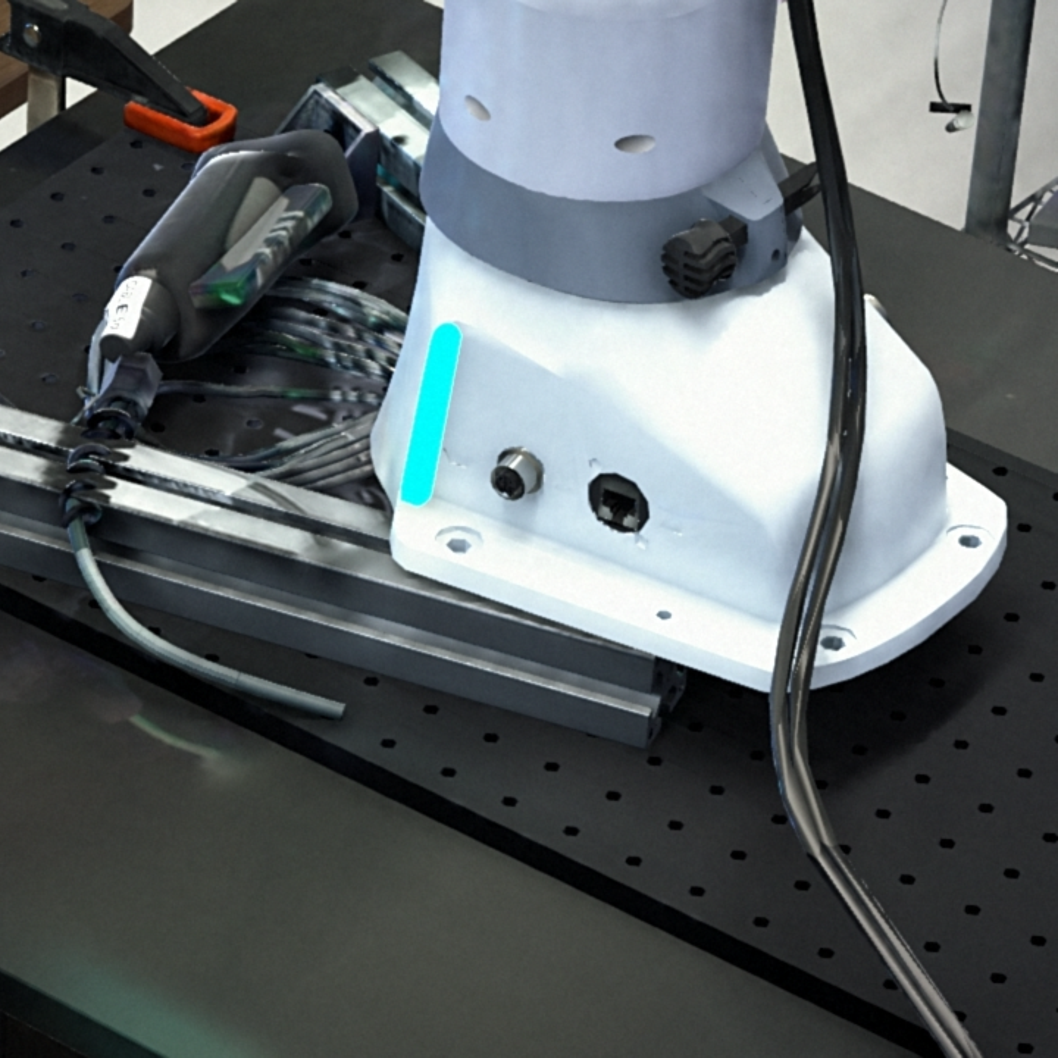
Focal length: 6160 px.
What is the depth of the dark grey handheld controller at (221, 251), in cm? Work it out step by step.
Real size ≈ 4.7 cm
Opposite edges: (176, 200), (261, 295)
Size in the image = √((261 − 176)² + (295 − 200)²) = 127 px
Depth = focal length × real size ÷ size in the image = 6160 × 4.7 ÷ 127 = 228.0 cm
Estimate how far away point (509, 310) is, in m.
2.057
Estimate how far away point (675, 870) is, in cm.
203.4
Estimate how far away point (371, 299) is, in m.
2.284
